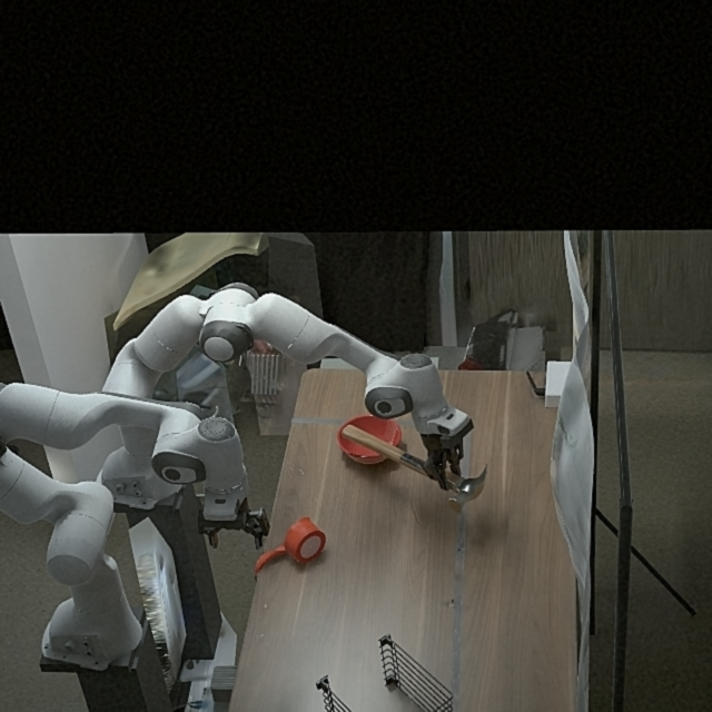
Input: Depth estimate for the orange-red cylinder at (303, 532), please.
Output: Roughly 3.37 m.
Input: Is point (30, 663) farther from the camera than the black wire rack at (393, 675), or is it the other way around?
Output: Point (30, 663).
Input: Distance of the hammer at (397, 453) from camera < 1 m? Write 1 for yes and 0 for no.
Output: 0
